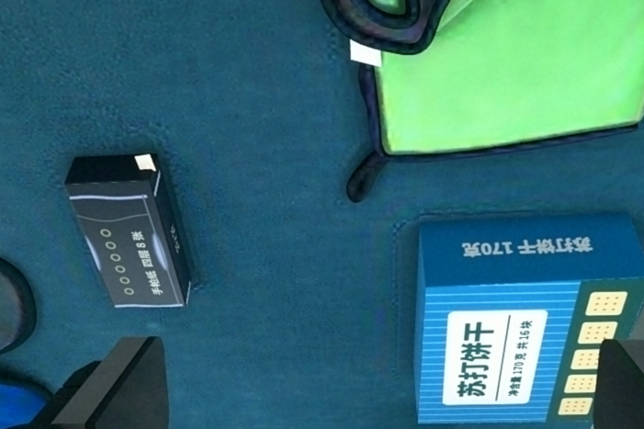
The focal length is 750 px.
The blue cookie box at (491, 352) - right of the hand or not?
yes

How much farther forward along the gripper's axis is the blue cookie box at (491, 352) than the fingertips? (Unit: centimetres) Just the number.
32.1

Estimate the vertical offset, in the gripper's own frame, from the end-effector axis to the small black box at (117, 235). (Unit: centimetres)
down 5.5

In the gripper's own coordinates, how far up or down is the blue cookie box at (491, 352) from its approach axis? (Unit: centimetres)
down 13.8

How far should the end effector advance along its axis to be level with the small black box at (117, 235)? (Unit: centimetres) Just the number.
30.5

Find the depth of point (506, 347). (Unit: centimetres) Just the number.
49.6

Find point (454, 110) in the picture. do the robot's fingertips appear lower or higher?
lower

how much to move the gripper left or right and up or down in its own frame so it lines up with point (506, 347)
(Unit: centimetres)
right 8.9 / down 13.3

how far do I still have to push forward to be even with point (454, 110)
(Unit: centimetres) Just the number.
27.9

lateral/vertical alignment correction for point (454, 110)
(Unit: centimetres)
right 4.4 / up 2.5

